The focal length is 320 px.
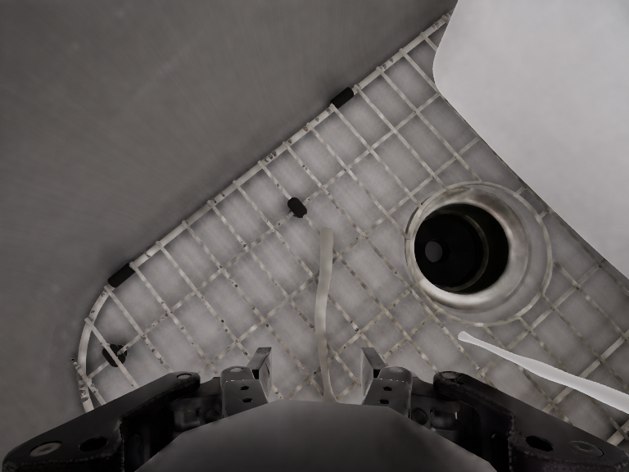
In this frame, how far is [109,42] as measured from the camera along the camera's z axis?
0.436ft

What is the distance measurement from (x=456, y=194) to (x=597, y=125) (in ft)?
0.45

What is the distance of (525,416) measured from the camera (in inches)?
3.42

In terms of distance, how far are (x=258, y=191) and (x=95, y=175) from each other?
13.0cm

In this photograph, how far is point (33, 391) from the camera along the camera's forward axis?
24.1 cm

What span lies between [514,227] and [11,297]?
1.325 ft

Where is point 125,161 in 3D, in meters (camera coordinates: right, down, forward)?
(-0.114, -0.045, 0.196)

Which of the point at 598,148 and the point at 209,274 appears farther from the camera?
the point at 209,274

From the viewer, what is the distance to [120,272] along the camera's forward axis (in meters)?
0.27

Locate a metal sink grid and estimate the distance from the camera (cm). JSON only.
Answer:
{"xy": [295, 205], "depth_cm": 27.1}

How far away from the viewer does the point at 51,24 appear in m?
0.11

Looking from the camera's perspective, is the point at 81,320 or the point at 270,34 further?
the point at 81,320

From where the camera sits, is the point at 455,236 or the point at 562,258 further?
the point at 455,236

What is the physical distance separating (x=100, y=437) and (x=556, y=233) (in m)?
0.36

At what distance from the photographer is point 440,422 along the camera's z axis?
114 mm

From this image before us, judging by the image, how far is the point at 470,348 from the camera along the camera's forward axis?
28.7 cm

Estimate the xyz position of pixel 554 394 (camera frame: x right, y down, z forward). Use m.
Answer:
(0.206, 0.136, 0.278)

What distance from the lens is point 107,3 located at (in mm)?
121
